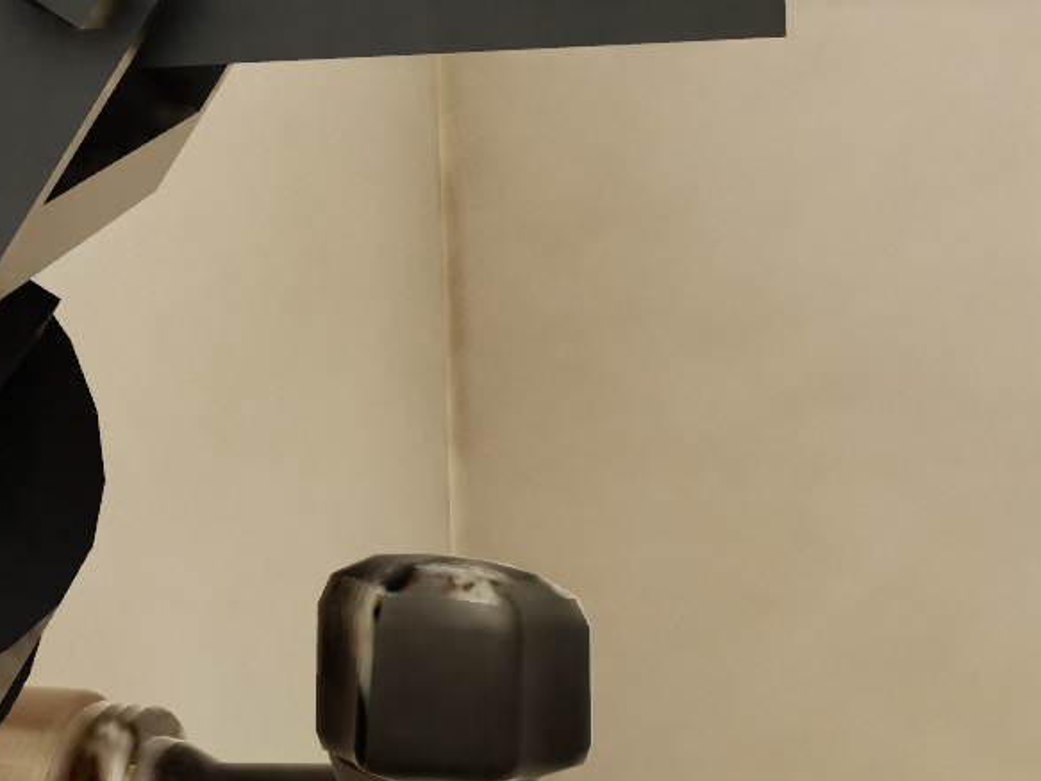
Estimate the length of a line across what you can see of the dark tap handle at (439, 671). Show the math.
Physical size ~ 3.0 cm
Opposite edges: (316, 671), (590, 671)
Apparent size = 590 - 316 = 274 px
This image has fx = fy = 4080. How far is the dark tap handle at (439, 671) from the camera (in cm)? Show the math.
Distance = focal length * physical size / apparent size = 4080 * 3.0 / 274 = 44.7 cm
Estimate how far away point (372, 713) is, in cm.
42.5
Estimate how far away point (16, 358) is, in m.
0.248
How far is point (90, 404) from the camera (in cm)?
25.4
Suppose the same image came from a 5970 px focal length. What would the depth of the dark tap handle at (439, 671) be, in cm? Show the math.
Distance = focal length * physical size / apparent size = 5970 * 3.0 / 274 = 65.4 cm
